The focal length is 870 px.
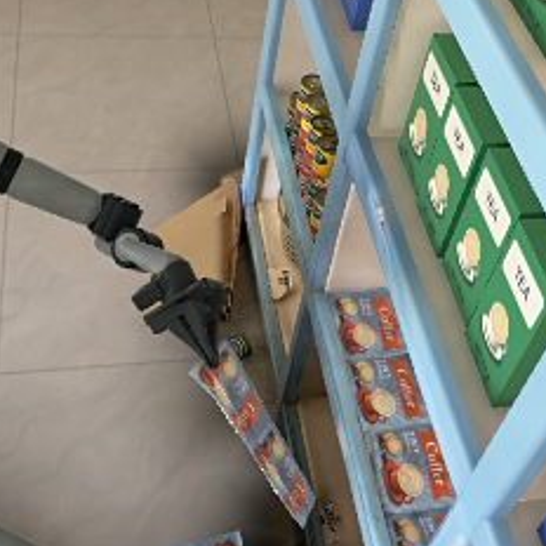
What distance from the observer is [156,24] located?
278.8cm

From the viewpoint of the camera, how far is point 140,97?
2.549m

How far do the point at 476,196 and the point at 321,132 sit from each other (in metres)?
0.575

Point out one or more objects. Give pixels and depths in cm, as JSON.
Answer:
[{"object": "coffee sachet strip", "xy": [250, 413], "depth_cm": 117.8}]

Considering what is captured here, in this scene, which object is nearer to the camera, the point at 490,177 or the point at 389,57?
the point at 490,177

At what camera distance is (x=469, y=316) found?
102.9 centimetres

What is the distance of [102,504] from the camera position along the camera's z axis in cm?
177.4

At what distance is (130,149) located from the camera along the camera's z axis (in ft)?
7.896

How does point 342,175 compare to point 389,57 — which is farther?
point 342,175

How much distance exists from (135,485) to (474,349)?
99.9cm

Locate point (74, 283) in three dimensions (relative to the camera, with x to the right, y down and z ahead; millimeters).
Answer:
(-470, 21, 2097)

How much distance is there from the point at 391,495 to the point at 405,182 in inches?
17.80

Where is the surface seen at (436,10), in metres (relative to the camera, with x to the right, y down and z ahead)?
(0.209, -0.335, 1.079)

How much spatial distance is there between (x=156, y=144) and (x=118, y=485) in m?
1.002

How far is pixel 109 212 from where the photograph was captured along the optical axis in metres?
1.207

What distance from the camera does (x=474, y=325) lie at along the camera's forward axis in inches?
39.60

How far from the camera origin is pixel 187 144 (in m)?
2.447

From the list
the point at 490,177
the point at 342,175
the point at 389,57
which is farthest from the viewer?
the point at 342,175
